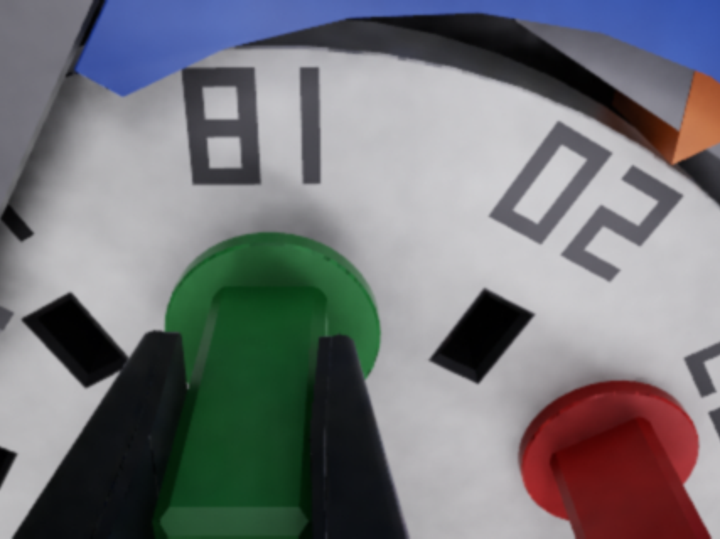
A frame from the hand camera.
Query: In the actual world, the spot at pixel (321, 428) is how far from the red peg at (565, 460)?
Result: 60 millimetres
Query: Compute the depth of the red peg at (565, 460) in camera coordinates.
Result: 112 millimetres
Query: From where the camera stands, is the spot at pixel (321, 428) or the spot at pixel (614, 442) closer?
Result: The spot at pixel (321, 428)
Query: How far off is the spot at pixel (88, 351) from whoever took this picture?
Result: 113 millimetres
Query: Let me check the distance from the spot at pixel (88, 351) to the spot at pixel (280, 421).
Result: 53 millimetres
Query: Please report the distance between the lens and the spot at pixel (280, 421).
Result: 70 millimetres
